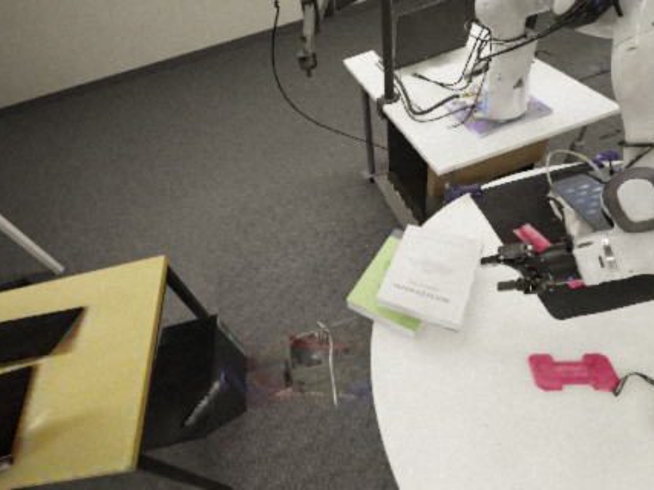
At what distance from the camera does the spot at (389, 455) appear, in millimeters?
719

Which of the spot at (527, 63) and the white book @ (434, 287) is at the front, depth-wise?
white book @ (434, 287)

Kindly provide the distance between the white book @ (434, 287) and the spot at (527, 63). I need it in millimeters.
749

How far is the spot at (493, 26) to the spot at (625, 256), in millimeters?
717

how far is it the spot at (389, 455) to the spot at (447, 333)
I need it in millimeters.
290

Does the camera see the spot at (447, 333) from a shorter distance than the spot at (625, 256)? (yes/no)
No.

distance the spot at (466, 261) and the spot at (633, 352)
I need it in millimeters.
352

